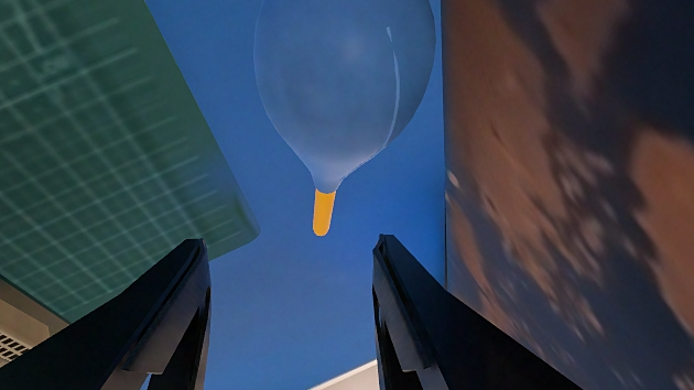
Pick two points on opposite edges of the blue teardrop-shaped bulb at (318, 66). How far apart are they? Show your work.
Physical size ≈ 4.5 cm
Endpoints: (256, 20), (402, 129)
Size in the image = √((402 − 256)² + (129 − 20)²) = 182 px
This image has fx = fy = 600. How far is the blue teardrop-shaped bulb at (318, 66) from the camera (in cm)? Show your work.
Depth = focal length × physical size ÷ size in the image = 600 × 4.5 ÷ 182 = 14.8 cm
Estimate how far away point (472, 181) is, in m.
0.22
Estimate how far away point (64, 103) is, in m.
0.16
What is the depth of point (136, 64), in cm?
15.9
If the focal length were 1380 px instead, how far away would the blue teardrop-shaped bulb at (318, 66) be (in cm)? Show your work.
Depth = focal length × physical size ÷ size in the image = 1380 × 4.5 ÷ 182 = 34.1 cm
